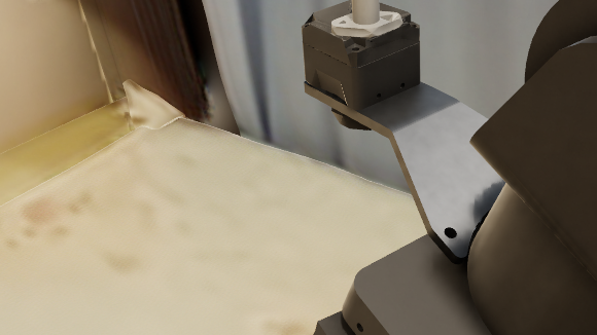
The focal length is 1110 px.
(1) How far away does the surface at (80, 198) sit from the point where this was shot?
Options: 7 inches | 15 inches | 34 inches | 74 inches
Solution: 34 inches
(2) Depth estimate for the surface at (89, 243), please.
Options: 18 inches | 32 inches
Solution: 32 inches
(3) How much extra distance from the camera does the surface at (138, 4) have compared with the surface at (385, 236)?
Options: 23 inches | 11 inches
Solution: 11 inches
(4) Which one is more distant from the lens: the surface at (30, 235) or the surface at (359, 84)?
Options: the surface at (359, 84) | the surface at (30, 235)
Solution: the surface at (30, 235)
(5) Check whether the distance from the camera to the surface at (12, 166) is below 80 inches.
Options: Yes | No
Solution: Yes
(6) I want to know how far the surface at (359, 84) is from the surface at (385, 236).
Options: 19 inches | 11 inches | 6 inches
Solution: 19 inches
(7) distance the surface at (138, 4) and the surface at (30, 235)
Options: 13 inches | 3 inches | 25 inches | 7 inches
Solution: 13 inches
